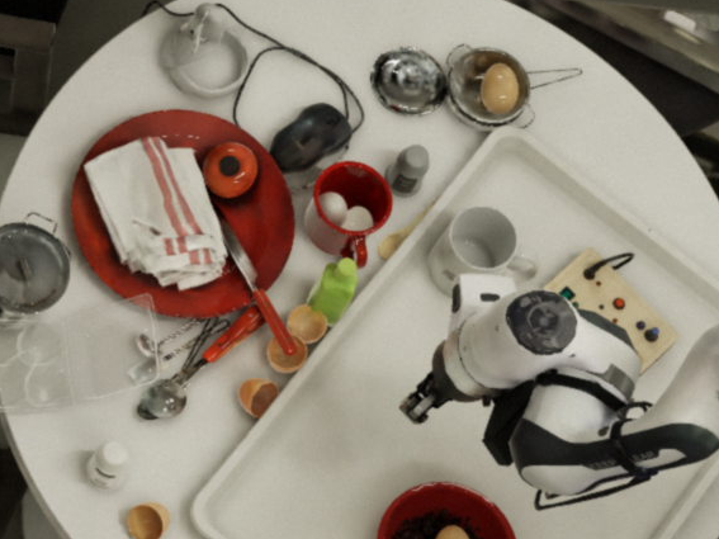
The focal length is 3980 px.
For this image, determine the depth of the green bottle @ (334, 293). About 4.46 m
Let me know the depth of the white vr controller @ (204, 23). About 4.51 m
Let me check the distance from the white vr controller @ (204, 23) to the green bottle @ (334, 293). About 0.34 m
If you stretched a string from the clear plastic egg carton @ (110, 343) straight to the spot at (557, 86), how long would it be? About 0.66 m
